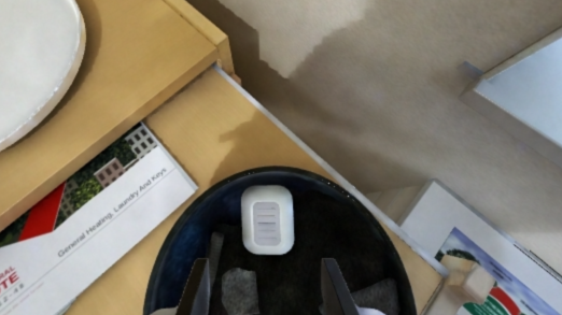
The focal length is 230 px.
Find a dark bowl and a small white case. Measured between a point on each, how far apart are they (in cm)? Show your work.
Dark bowl: at (199, 214), depth ≈ 19.1 cm
Small white case: at (265, 200), depth ≈ 18.9 cm
Gap in the image plane ≈ 5.6 cm
Depth gap = 19.1 − 18.9 = 0.2 cm
Straight-line distance = √(gap in the image plane² + depth gap²) = √(5.6² + 0.2²) = 5.6 cm
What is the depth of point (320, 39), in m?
0.310
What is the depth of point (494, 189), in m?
0.270
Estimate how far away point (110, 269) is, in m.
0.220
